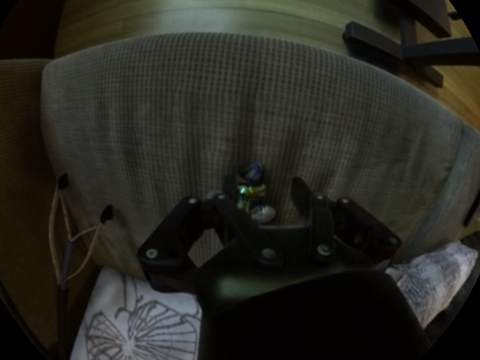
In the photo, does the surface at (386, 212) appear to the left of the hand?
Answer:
No.
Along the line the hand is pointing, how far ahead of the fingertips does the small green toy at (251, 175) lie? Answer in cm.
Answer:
1.4 cm.
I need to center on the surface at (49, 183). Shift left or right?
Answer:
Left.
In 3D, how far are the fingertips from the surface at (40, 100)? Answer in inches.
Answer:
14.7 in.
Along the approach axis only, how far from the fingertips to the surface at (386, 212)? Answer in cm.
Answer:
3.1 cm.
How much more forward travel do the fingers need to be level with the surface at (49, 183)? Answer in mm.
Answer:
44 mm.
